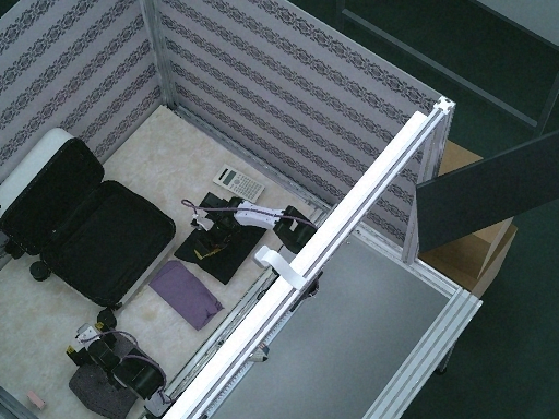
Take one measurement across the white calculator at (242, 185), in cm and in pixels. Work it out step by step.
Actual size ≈ 17.2 cm
Opposite edges: (218, 172), (260, 195)
Size in pixels = sqrt((260 - 218)^2 + (195 - 172)^2) = 48 px
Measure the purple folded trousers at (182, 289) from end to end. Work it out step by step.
Actual size ≈ 24.6 cm
Opposite edges: (160, 269), (212, 318)
Size in pixels = sqrt((212 - 160)^2 + (318 - 269)^2) = 71 px
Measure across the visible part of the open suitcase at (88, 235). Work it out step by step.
Actual size ≈ 53.5 cm
Opposite edges: (13, 170), (141, 282)
Size in pixels = sqrt((141 - 13)^2 + (282 - 170)^2) = 170 px
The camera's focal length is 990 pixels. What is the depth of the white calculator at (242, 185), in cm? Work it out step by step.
Depth = focal length * actual size / size in pixels = 990 * 17.2 / 48 = 354.8 cm
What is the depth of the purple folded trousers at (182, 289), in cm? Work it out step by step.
Depth = focal length * actual size / size in pixels = 990 * 24.6 / 71 = 343.0 cm
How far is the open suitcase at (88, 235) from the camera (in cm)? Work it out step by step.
Depth = focal length * actual size / size in pixels = 990 * 53.5 / 170 = 311.6 cm
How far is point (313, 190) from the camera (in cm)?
344.3
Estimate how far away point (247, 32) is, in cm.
287.6
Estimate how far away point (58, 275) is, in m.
3.19
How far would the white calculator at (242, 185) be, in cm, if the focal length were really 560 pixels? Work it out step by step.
Depth = focal length * actual size / size in pixels = 560 * 17.2 / 48 = 200.7 cm
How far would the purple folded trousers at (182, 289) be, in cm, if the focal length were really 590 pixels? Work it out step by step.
Depth = focal length * actual size / size in pixels = 590 * 24.6 / 71 = 204.4 cm
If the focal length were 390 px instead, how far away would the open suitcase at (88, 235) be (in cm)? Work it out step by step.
Depth = focal length * actual size / size in pixels = 390 * 53.5 / 170 = 122.7 cm
